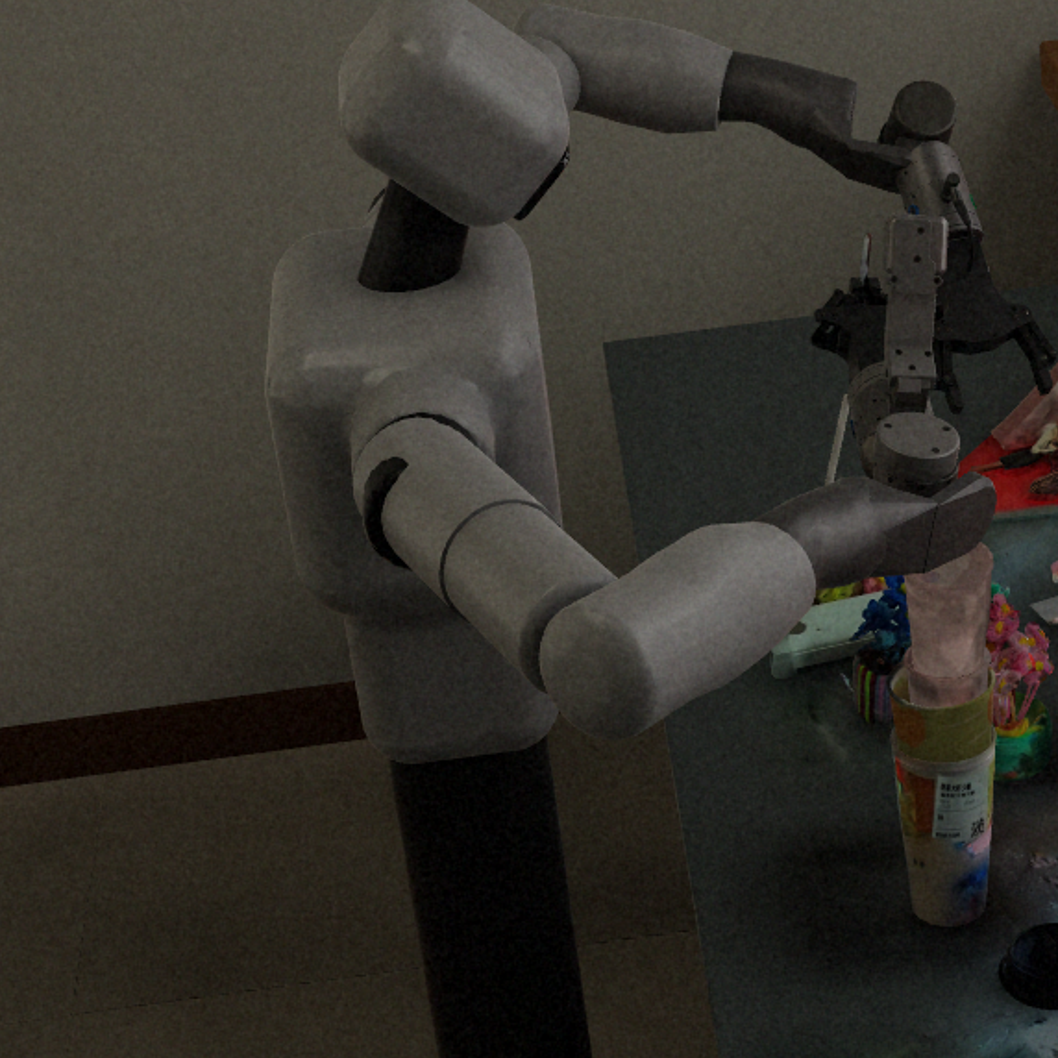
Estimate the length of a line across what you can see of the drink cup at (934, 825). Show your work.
True size ≈ 7.1 cm
Edges: (901, 825), (990, 825)
Apparent size = 990 - 901 = 89 px
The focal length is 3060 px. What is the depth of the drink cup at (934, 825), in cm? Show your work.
Distance = focal length * true size / apparent size = 3060 * 7.1 / 89 = 244.1 cm
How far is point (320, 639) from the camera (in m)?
4.155
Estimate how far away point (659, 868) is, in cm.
388.0
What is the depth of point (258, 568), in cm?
409.7
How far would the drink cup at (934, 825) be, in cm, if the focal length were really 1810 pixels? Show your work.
Distance = focal length * true size / apparent size = 1810 * 7.1 / 89 = 144.4 cm
